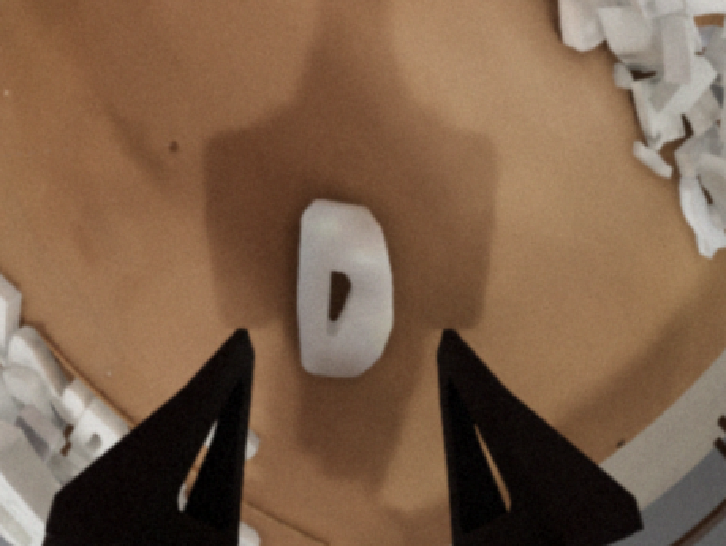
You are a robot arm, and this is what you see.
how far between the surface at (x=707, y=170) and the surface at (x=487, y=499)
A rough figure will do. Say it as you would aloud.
seventeen centimetres
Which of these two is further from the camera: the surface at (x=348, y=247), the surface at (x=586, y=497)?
the surface at (x=348, y=247)
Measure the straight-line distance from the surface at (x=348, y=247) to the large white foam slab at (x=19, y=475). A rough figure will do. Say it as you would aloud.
twenty centimetres
